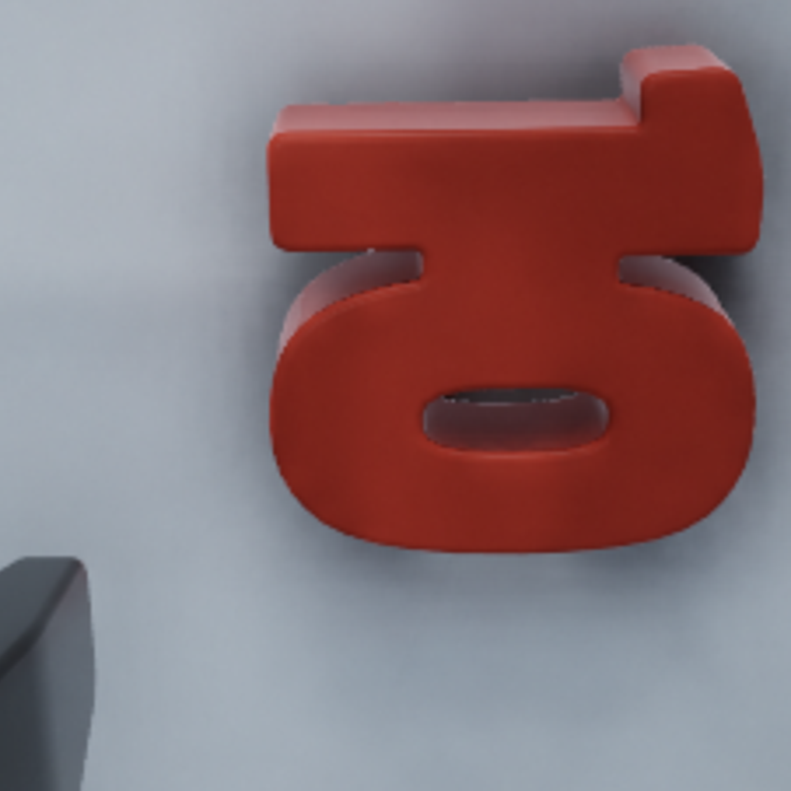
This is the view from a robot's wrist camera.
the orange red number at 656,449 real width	0.033m
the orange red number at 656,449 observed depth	0.132m
